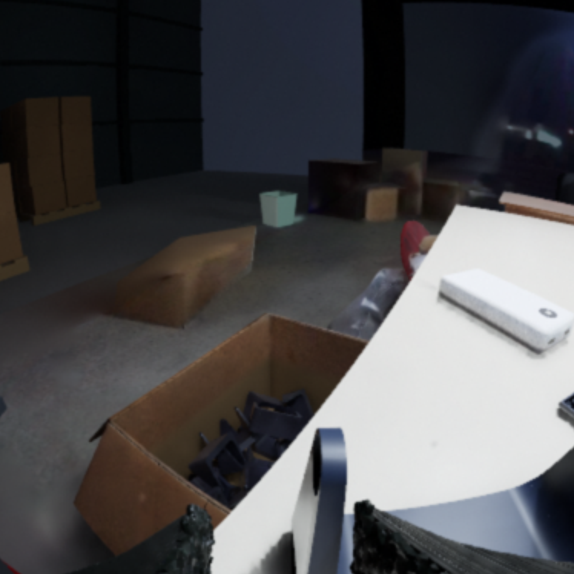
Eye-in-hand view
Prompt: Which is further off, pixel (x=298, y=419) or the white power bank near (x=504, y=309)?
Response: pixel (x=298, y=419)

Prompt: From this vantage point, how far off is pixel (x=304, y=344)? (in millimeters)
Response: 1127 mm

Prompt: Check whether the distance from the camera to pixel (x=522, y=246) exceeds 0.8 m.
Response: no

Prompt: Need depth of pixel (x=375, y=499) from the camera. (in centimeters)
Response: 17.8 cm

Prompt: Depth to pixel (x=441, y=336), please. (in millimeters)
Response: 338 mm

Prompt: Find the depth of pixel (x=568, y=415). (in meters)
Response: 0.220 m

